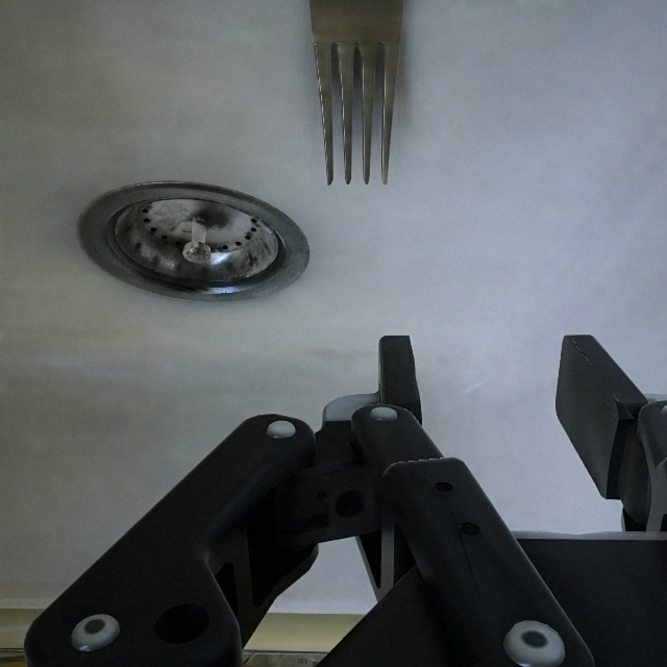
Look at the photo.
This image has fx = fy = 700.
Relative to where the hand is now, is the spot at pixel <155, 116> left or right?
Left.
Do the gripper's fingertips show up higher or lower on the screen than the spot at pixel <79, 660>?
Higher.
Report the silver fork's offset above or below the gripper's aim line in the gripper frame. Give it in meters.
0.080 m up.
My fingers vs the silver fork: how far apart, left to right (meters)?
0.035 m to the left.
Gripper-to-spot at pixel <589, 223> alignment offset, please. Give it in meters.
0.074 m to the right, then 0.002 m up.
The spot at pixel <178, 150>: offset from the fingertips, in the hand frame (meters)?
0.101 m to the left, then 0.037 m up, then 0.126 m forward.
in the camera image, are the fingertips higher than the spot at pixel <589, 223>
No.
